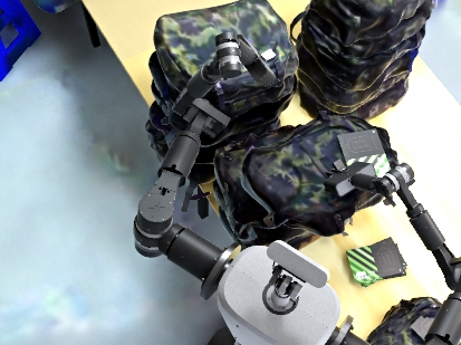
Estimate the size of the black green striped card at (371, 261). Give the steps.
Actual size: about 20.2 cm
Opposite edges: (350, 266), (398, 256)
Apparent size = sqrt((398 - 350)^2 + (266 - 256)^2) = 49 px
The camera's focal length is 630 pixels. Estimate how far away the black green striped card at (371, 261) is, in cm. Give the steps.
Distance = focal length * actual size / apparent size = 630 * 20.2 / 49 = 259.7 cm
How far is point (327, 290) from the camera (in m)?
1.580
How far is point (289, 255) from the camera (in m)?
1.433
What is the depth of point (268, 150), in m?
2.048
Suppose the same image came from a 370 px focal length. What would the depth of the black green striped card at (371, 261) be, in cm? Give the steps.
Distance = focal length * actual size / apparent size = 370 * 20.2 / 49 = 152.5 cm
